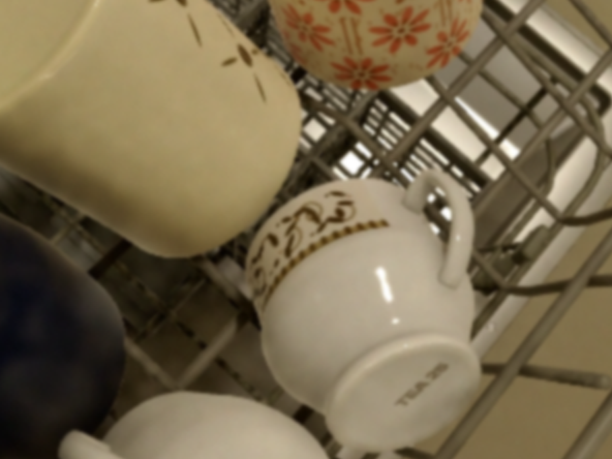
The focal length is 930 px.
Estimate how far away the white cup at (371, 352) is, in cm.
28.1
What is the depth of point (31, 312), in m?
0.246
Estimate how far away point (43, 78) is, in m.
0.235
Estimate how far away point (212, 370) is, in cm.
66.1
